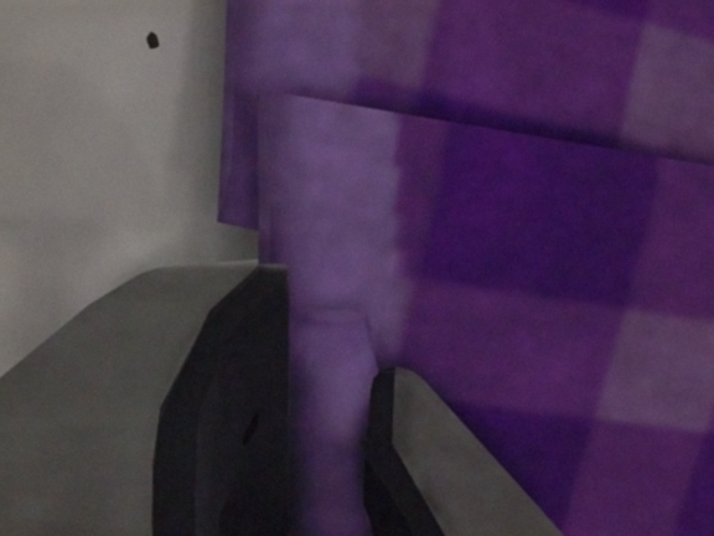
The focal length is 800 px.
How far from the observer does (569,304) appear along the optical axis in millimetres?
94

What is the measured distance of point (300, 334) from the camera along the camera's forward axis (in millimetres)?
87

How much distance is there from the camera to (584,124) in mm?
96

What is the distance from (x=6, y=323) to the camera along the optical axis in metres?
0.10

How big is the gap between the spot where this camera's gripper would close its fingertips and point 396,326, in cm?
1.0

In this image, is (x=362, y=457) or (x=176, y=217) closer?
(x=362, y=457)

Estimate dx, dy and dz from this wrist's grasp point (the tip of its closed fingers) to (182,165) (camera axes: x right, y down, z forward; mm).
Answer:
(-19, -26, 6)

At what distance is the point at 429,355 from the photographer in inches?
3.69

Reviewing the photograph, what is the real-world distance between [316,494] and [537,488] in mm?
35

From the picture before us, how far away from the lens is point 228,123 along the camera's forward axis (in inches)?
3.52

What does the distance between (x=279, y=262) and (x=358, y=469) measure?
0.02m

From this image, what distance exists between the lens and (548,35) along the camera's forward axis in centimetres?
9.5

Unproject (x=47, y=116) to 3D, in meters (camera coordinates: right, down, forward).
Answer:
(-0.038, -0.019, 0.097)

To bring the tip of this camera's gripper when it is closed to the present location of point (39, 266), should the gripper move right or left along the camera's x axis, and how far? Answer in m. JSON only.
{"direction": "left", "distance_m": 0.037}

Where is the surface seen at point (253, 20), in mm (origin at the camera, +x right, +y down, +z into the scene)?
(-12, -28, 89)

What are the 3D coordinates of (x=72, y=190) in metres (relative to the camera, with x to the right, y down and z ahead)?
(-0.036, -0.010, 0.099)

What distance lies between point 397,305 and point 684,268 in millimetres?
34

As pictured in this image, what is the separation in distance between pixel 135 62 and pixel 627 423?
75 mm

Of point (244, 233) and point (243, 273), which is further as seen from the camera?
point (244, 233)

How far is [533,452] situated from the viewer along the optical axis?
0.10m

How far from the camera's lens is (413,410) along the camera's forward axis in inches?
3.14

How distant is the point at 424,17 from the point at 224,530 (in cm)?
6.0
